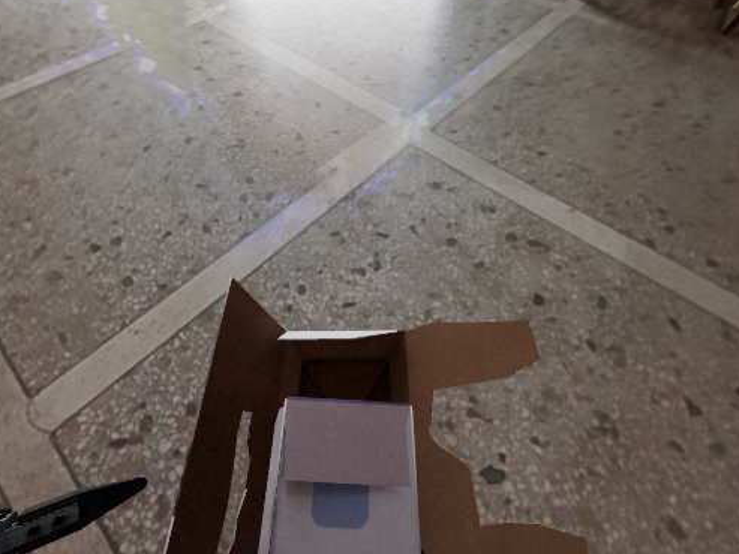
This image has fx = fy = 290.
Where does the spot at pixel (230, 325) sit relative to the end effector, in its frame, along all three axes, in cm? 9.3 to the left, 9.6 up and 9.2 forward
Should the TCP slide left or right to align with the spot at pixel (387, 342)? right
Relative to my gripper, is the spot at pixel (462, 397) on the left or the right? right
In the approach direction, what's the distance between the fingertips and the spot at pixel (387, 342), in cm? 28.3
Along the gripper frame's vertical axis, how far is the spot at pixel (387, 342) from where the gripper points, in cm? 6.3 up
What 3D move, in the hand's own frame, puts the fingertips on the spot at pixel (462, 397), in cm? 19.8 to the right, 3.8 down and 35.6 forward
